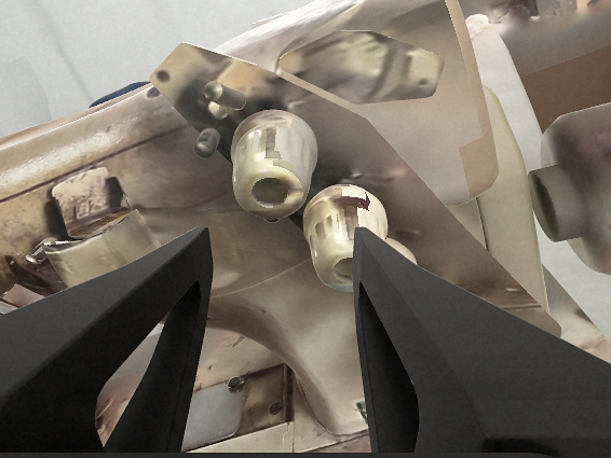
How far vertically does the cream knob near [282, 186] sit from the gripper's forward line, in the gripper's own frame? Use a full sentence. The vertical component of the cream knob near [282, 186]'s offset from the gripper axis, in the wrist image, is 0.004 metres up.
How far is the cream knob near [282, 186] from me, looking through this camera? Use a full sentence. The cream knob near [282, 186] appears at a camera distance of 0.138 metres.
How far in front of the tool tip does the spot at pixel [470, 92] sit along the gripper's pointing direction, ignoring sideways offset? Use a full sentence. For the fingertips to be even with the spot at pixel [470, 92], the arm must advance 0.085 metres.
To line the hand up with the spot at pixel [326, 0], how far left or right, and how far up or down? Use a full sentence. Relative to where the gripper currently aims, the spot at pixel [326, 0] lies 0.015 metres to the right and 0.044 metres up.
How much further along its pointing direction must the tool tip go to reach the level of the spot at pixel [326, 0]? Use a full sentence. Counting only the direction the gripper points, the spot at pixel [326, 0] is ahead of the jaw tips by 0.123 metres.
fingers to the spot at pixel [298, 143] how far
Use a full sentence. The gap between the jaw tips and the spot at pixel [298, 143] is about 0.039 metres.
